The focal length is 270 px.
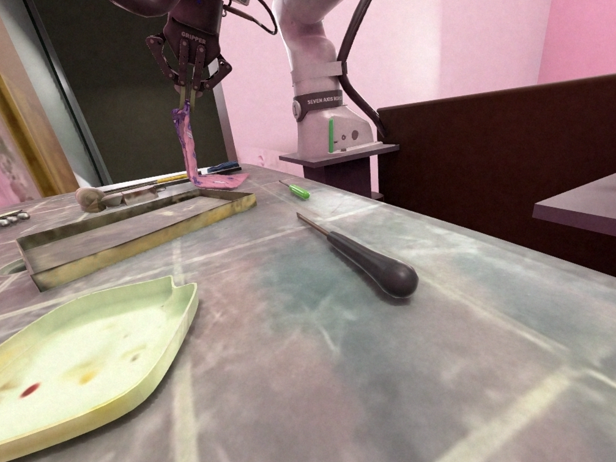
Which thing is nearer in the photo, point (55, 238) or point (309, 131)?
point (55, 238)

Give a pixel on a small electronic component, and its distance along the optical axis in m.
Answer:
(10, 218), 0.437 m

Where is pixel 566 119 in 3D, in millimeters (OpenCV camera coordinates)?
(345, -150, 360)

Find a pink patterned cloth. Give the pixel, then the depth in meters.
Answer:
(186, 145), 0.460 meters

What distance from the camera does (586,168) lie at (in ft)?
1.162

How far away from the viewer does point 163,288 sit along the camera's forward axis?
175mm

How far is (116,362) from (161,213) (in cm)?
28.9

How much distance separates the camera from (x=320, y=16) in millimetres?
556

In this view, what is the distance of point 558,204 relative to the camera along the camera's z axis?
213 mm

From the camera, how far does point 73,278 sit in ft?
0.727

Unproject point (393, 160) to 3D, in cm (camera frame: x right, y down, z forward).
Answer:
(22.2, -18.4, 70.0)

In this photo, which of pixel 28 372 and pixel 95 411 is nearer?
pixel 95 411

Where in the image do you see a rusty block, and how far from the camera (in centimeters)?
(143, 197), 47.3 centimeters

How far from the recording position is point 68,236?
0.333 m

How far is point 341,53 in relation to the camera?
0.572 metres

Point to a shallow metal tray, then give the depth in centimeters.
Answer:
(98,245), 28.9 centimeters

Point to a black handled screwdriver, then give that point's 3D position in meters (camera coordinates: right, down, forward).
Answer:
(390, 278), at (0.043, 0.025, 0.140)

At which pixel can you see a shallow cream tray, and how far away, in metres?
[132,340], 0.141 metres

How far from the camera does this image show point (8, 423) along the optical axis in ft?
0.347

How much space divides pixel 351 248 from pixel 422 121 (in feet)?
1.699

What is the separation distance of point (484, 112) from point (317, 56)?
1.123ft

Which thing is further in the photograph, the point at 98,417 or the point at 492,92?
the point at 492,92

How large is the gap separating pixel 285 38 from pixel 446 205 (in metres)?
0.515
